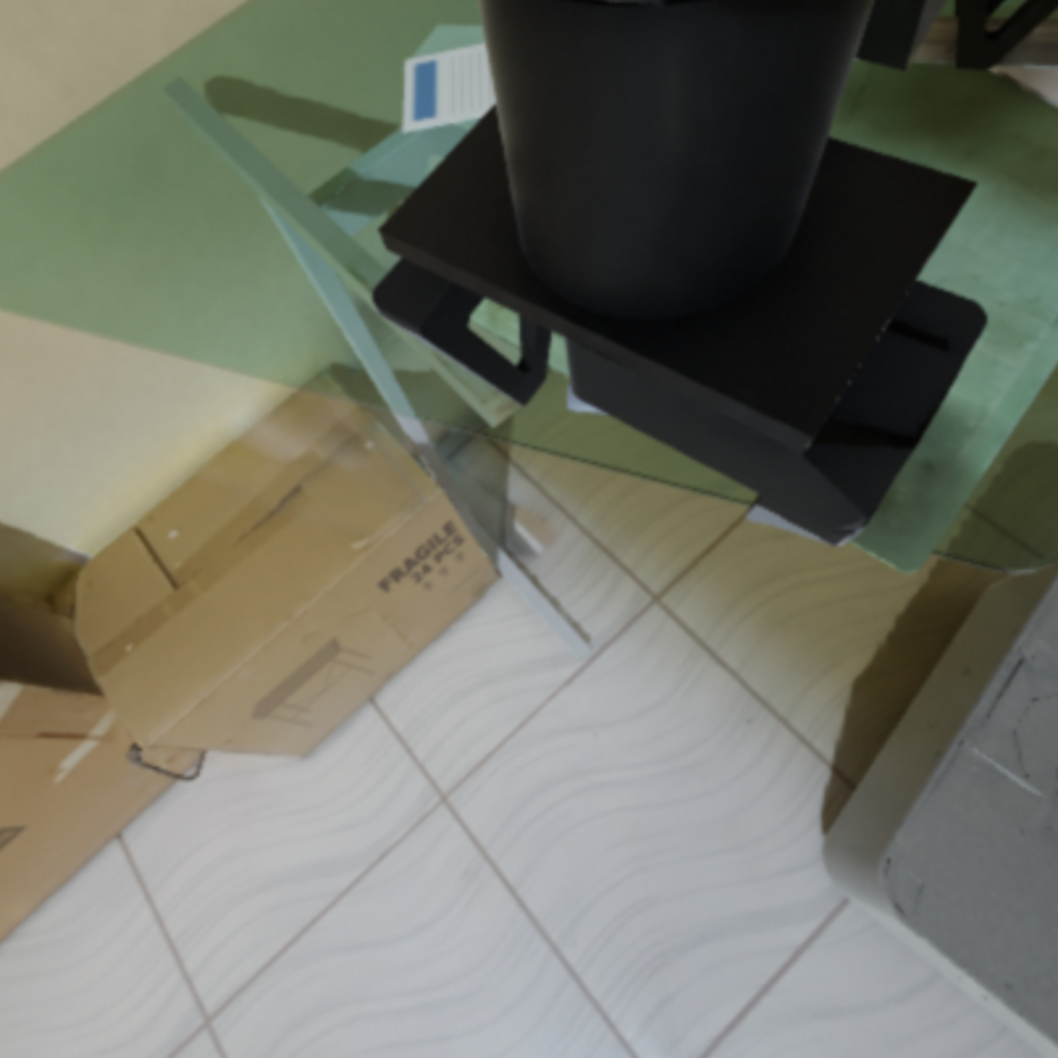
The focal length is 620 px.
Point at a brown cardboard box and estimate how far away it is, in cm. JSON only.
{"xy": [379, 563], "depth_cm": 73.5}
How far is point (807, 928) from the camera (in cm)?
81.2
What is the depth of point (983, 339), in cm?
27.8
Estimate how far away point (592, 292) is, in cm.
11.8
